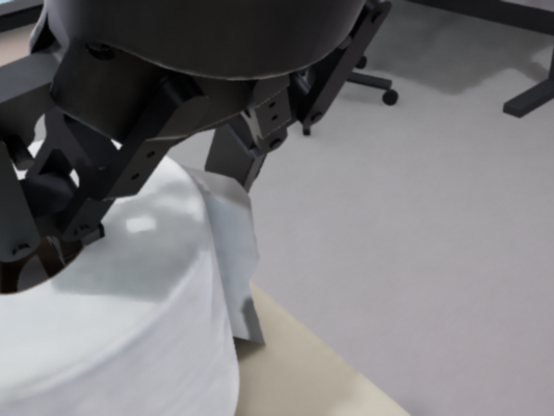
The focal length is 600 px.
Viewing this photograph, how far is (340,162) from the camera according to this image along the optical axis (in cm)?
192.7

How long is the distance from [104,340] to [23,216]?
40 millimetres

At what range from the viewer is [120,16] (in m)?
0.113

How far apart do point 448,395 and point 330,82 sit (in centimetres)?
110.5

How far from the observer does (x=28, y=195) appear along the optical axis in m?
0.175

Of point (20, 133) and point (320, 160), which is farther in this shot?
point (320, 160)

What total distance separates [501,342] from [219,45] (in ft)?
4.260

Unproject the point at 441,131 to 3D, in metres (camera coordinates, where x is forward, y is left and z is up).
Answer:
(2.024, -0.561, 0.261)

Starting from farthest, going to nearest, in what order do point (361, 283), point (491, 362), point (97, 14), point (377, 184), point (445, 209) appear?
1. point (377, 184)
2. point (445, 209)
3. point (361, 283)
4. point (491, 362)
5. point (97, 14)

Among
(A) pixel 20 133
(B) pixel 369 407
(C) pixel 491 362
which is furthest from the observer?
(C) pixel 491 362

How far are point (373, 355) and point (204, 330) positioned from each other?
1137 mm

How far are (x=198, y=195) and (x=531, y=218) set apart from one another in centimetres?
156.2

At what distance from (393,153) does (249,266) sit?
5.732 feet

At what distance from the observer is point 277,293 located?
1.465 metres

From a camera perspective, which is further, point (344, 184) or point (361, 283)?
point (344, 184)

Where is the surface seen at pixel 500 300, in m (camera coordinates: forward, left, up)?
(1.371, -0.518, -0.213)

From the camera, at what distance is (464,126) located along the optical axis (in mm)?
2037

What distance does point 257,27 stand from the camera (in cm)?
11.2

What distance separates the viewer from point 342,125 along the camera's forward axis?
2.129m

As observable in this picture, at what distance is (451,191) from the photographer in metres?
1.735

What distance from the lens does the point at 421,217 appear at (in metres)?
1.650

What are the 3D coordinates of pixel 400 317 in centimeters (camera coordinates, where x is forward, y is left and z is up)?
(136.0, -28.3, -25.1)

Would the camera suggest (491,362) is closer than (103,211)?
No
